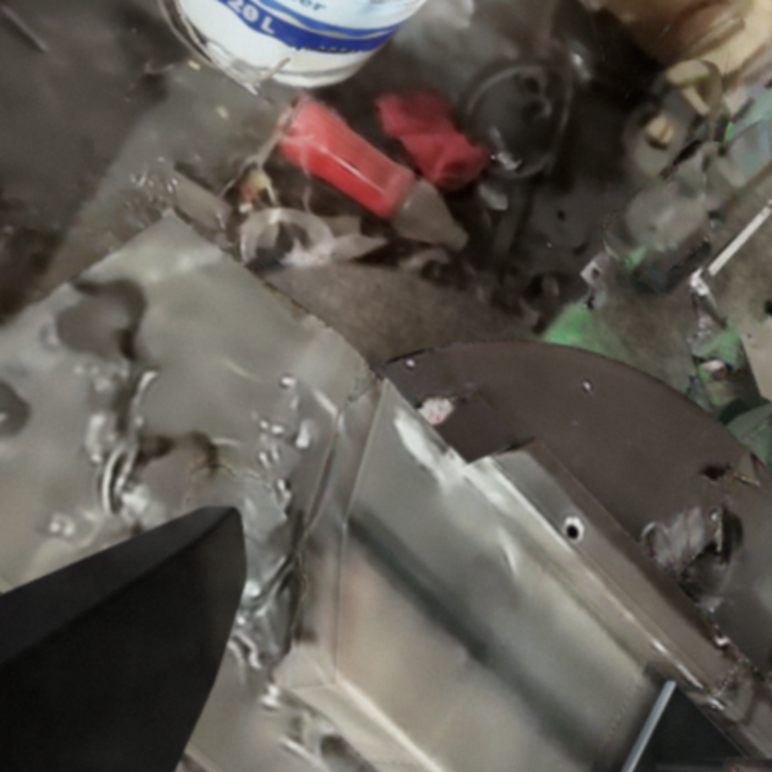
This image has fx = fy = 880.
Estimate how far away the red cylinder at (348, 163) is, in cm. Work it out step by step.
Real size ≈ 22.1 cm
Endpoints: (292, 123), (450, 236)
Size in the image = √((450 − 292)² + (236 − 123)²) = 194 px
Distance = focal length × real size / size in the image = 880 × 22.1 / 194 = 100.2 cm
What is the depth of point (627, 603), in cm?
27.1
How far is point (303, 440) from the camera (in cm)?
28.2
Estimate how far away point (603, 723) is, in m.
0.272
